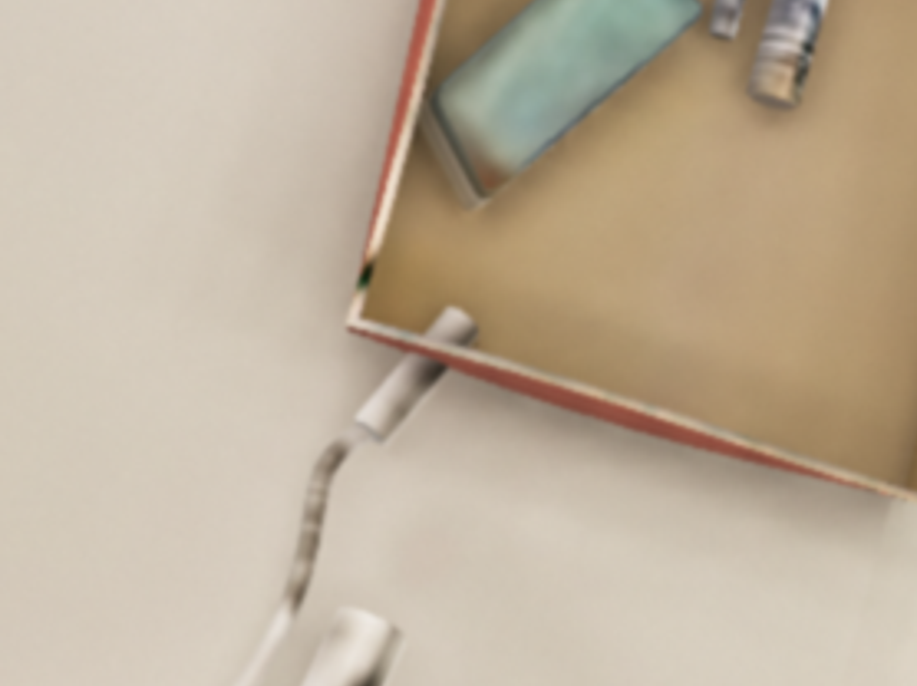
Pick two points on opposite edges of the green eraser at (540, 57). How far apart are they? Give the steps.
Actual size ≈ 4.4 cm
Opposite edges: (508, 22), (590, 113)
Size in the image = √((590 - 508)² + (113 - 22)²) = 122 px
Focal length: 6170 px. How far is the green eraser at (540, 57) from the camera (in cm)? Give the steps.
Depth = focal length × actual size / size in the image = 6170 × 4.4 / 122 = 222.5 cm
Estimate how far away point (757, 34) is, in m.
2.261
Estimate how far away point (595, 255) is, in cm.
222.0
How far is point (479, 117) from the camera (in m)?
2.183
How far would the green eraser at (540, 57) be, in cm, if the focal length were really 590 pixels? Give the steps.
Depth = focal length × actual size / size in the image = 590 × 4.4 / 122 = 21.3 cm
